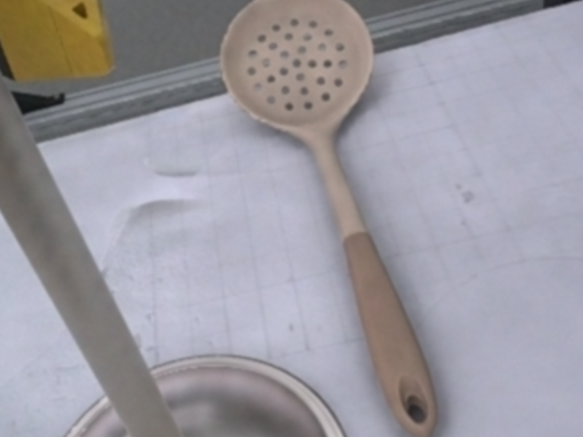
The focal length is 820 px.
Point (279,143) and the brown slotted spoon at (401,389): which is further from the camera? Answer: Point (279,143) is further.
I'd like to know which is nearer the camera: point (172,368) or point (399,55). Answer: Going with point (172,368).
Tell me if point (538,378) is farther away than point (546,72). (Y/N) Answer: N.
Point (106,412) is how far from the camera? Round it. Answer: Looks like 16 inches.
Let me know whether point (196,335) is farther from the camera than 40 inches. (Y/N) Answer: N.
What is the true 3D distance from point (399,55) to point (279,143)? Round it. Answer: About 5 inches apart.
